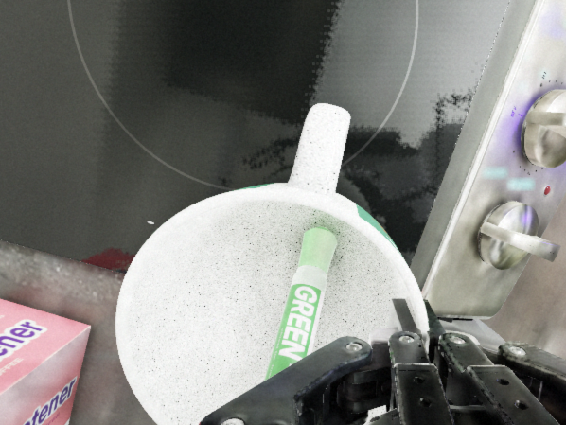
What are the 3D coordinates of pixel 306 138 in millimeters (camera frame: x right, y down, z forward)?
(12, -26, 141)

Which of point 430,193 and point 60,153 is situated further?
point 60,153

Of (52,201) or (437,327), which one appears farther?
(52,201)

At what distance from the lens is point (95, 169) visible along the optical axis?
0.268m

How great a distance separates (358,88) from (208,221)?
12.8cm

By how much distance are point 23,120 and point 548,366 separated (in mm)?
310

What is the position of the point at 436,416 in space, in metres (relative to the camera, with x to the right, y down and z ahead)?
(0.036, 0.046, 0.072)

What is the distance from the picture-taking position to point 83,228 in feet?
0.906

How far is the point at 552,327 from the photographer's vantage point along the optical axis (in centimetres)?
111.4

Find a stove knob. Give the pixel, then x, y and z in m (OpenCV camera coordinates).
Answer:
(551, 115), at (0.169, -0.058, 0.204)

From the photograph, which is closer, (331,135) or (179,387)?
(331,135)

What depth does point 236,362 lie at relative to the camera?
0.676 ft

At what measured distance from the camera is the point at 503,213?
228 millimetres

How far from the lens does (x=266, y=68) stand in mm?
240

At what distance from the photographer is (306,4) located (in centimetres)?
23.1

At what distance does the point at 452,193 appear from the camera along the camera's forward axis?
0.233 meters

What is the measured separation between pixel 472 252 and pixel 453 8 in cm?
15.9

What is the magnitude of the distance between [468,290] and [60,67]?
0.310 m
